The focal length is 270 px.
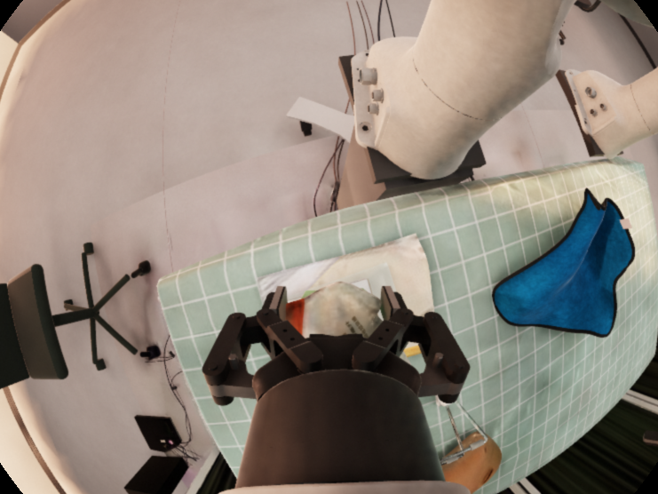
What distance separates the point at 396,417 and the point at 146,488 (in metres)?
1.549

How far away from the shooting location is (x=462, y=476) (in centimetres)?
26.5

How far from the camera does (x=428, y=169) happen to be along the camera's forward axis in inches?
12.13

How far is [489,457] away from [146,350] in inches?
51.35

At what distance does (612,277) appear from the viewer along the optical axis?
0.971 ft

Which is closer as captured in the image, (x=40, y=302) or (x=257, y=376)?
(x=257, y=376)

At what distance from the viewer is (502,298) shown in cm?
32.2

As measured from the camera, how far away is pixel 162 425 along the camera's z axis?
988 mm

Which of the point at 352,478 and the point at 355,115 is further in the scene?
the point at 355,115

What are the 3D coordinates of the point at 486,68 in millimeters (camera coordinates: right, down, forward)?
(105, -118, 131)

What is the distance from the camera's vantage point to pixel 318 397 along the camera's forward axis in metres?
0.078

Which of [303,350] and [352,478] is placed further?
[303,350]

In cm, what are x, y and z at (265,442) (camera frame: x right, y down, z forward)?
(-1.9, 6.0, 6.7)

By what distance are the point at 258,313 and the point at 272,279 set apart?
0.527 ft

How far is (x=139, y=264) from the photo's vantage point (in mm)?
1000

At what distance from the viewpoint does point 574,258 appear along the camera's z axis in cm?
29.0

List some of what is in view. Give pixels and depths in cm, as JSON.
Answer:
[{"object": "blue cloth", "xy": [585, 274], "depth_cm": 33.6}, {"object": "notebook", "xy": [414, 288], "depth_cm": 32.3}, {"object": "metal wire rack", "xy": [482, 434], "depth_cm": 20.8}, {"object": "flat black box", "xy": [152, 426], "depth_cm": 98.6}, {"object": "office chair", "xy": [29, 308], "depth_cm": 54.4}]

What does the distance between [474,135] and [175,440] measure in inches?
64.39
